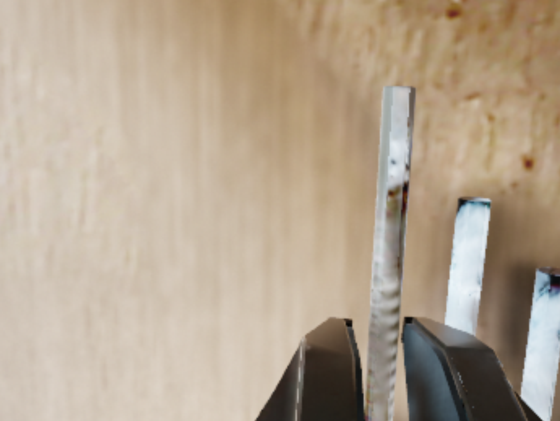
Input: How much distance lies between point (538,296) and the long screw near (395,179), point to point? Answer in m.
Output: 0.054 m
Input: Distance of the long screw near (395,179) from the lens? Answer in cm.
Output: 9.6 cm
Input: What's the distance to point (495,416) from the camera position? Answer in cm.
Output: 6.2 cm
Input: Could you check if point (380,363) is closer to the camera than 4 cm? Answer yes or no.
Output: no
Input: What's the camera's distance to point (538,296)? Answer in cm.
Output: 12.2 cm
